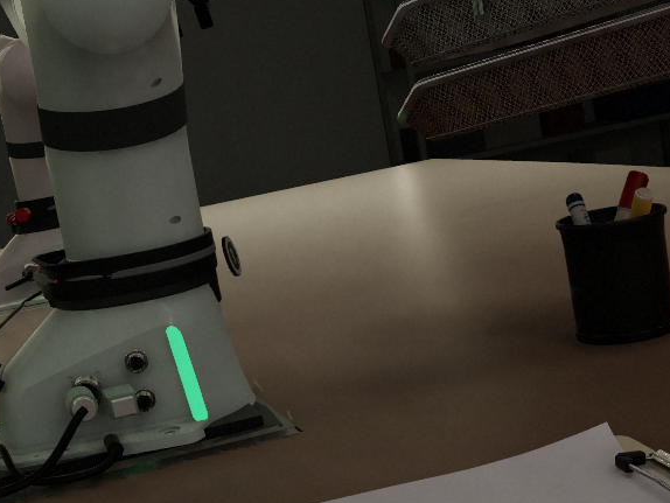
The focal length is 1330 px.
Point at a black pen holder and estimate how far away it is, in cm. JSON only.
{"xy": [629, 285], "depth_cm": 105.9}
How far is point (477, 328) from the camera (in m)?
1.233
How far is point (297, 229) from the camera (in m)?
2.309
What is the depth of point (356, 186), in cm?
291.5
